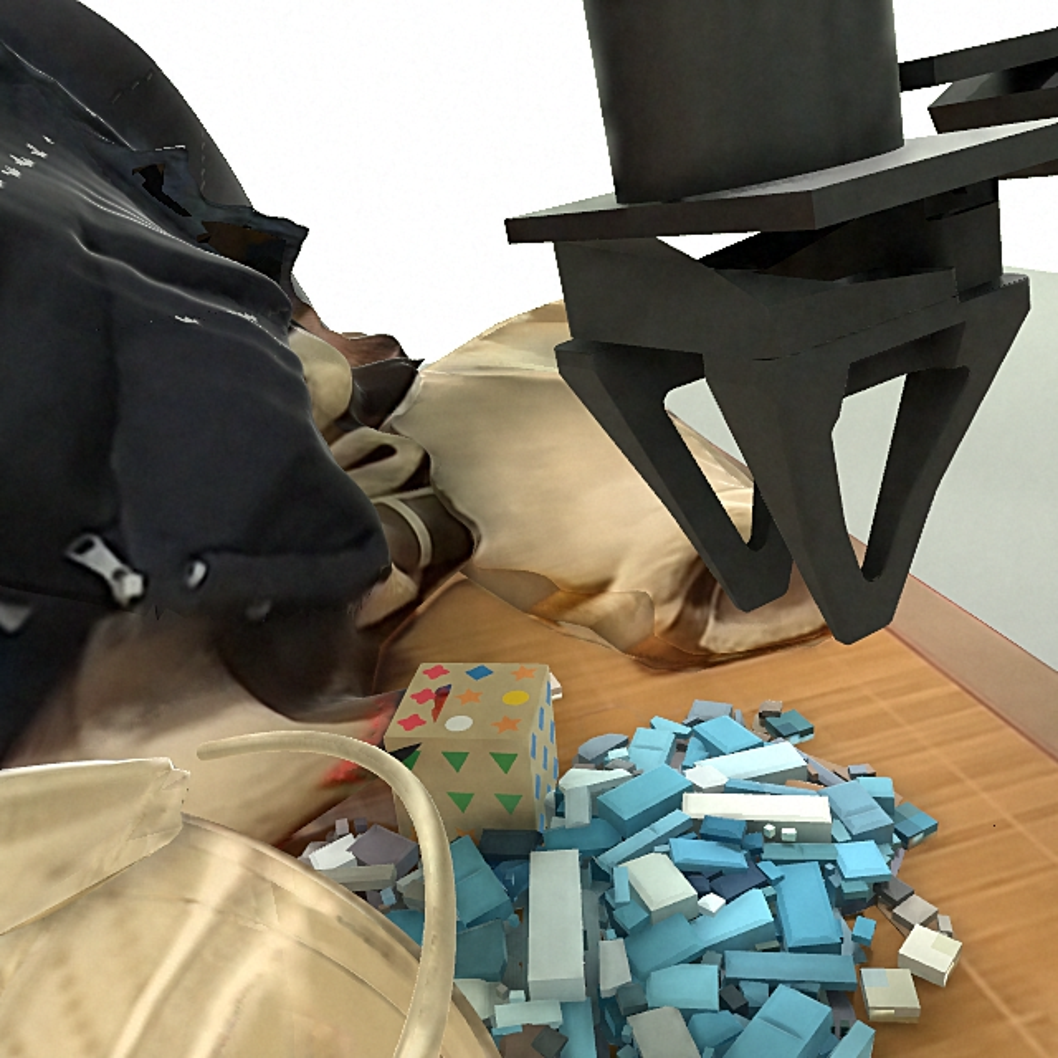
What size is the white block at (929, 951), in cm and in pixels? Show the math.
True span: about 1.6 cm
Opposite edges: (919, 976), (938, 934)
Span in pixels = sqrt((938 - 919)^2 + (976 - 934)^2) = 46 px
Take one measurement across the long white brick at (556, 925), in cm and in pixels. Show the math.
True span: about 1.7 cm
Opposite edges: (529, 925), (581, 925)
Span in pixels = 581 - 529 = 52 px
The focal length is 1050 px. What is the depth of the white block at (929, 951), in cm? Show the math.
Depth = focal length * true span / span in pixels = 1050 * 1.6 / 46 = 36.5 cm
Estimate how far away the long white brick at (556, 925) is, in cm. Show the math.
Depth = focal length * true span / span in pixels = 1050 * 1.7 / 52 = 34.3 cm
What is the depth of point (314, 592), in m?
0.496
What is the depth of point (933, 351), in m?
0.205
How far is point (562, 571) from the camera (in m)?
0.564
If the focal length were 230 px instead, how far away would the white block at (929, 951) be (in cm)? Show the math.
Depth = focal length * true span / span in pixels = 230 * 1.6 / 46 = 8.0 cm
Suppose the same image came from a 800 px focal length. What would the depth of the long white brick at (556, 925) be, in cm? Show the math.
Depth = focal length * true span / span in pixels = 800 * 1.7 / 52 = 26.2 cm
